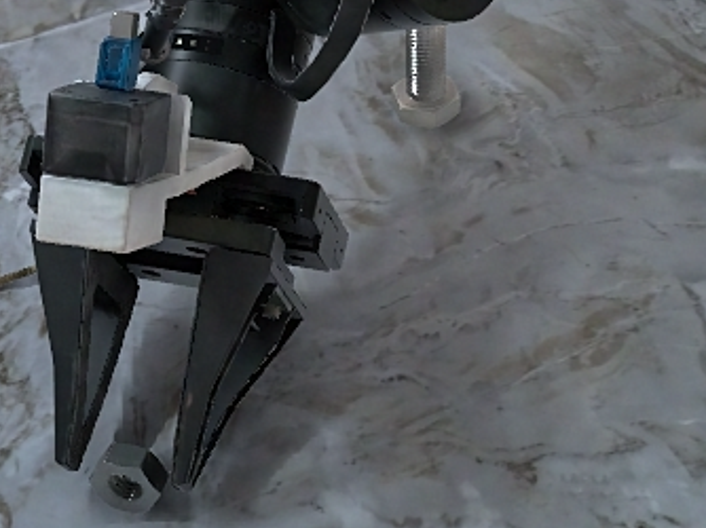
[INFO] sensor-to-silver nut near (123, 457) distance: 83.8 cm
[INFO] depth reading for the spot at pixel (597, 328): 90.9 cm
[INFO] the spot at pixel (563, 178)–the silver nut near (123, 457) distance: 22.4 cm
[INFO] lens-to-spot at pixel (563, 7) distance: 105.0 cm
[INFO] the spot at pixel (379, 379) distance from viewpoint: 89.3 cm
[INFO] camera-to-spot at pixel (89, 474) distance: 86.3 cm
